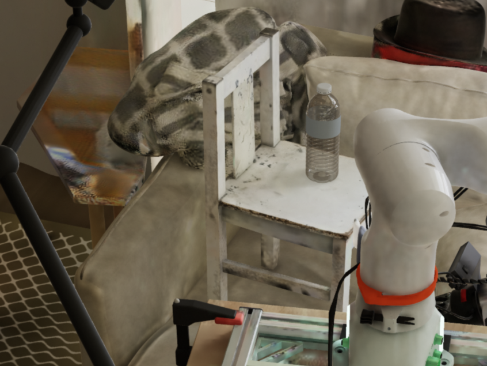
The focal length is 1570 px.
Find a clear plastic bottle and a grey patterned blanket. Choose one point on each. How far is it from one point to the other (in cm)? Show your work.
Clear plastic bottle: pixel (323, 166), depth ≈ 300.4 cm
Grey patterned blanket: pixel (209, 53), depth ≈ 326.0 cm
Difference in the image plane ≈ 34.3 cm
Depth difference = 326.0 − 300.4 = 25.6 cm
Straight-line distance = √(difference in the image plane² + depth difference²) = √(34.3² + 25.6²) = 42.8 cm
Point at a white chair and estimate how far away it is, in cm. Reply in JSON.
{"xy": [271, 193], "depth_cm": 298.7}
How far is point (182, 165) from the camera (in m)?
3.224
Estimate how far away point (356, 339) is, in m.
2.314
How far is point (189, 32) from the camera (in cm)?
330.6
